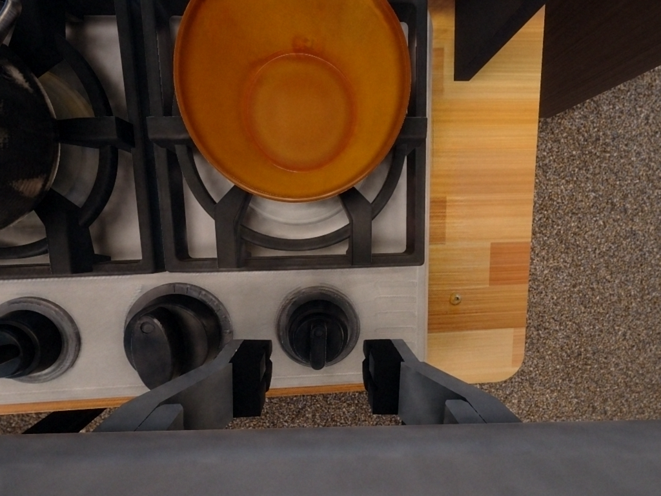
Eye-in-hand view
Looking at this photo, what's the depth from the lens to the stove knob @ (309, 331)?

115 mm

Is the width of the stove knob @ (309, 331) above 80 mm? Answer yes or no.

no

